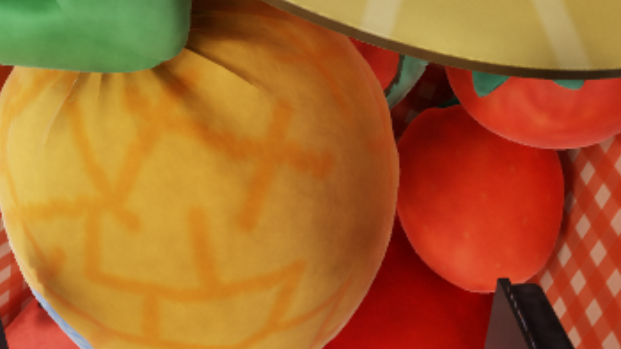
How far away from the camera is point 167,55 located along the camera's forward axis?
100 millimetres

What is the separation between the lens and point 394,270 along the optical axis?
18.5 cm

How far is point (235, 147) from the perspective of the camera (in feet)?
0.335

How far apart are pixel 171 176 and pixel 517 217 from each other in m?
0.106

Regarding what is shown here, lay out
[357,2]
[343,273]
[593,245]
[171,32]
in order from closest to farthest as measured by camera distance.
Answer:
1. [357,2]
2. [171,32]
3. [343,273]
4. [593,245]

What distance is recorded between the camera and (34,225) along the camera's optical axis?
0.114 m

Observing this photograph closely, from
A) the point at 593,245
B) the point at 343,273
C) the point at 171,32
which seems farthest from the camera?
the point at 593,245

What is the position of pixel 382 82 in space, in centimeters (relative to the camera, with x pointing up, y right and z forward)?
(2.2, 1.7, 15.9)

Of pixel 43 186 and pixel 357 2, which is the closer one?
pixel 357 2

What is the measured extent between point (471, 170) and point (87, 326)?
0.104 metres

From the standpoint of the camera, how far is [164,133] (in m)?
0.101

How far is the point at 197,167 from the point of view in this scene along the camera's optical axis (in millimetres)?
100

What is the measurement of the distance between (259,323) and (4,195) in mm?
54

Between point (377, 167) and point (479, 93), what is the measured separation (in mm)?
47

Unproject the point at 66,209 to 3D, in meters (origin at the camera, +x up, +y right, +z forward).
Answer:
(-0.006, -0.041, 0.109)

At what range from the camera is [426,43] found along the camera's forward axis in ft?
0.239

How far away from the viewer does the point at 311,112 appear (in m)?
0.107

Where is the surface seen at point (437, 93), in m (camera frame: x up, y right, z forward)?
(0.025, 0.039, 0.206)

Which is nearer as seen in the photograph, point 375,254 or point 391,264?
point 375,254

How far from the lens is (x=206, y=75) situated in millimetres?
104

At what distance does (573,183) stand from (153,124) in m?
0.134

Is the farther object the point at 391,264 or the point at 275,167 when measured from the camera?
the point at 391,264

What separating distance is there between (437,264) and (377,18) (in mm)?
121
